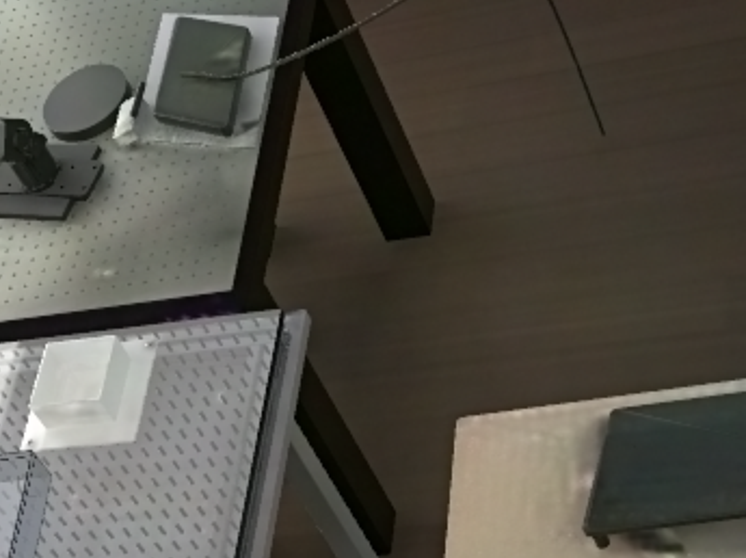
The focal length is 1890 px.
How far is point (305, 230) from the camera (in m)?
3.707
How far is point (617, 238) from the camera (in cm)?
337.0
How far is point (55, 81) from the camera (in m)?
3.013
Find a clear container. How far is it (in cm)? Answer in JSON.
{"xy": [1, 515], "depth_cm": 252.5}
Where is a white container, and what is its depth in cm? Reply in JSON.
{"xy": [113, 375], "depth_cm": 253.9}
